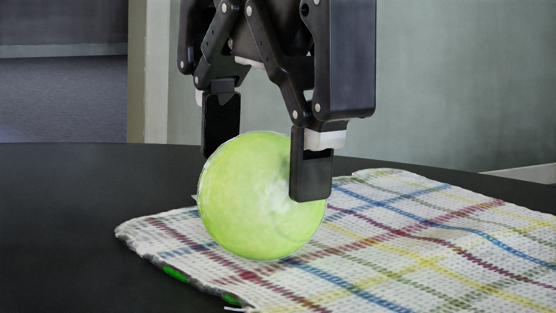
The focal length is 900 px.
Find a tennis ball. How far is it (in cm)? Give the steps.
Pixel: (259, 164)
Edge pixels: (223, 143), (291, 254)
Apparent size = sqrt((291 - 223)**2 + (254 - 143)**2) = 130 px
True size ~ 6.7 cm
Distance = focal length * true size / apparent size = 900 * 6.7 / 130 = 46.4 cm
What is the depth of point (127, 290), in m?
0.438
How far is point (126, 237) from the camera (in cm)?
49.8
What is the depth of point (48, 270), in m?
0.459
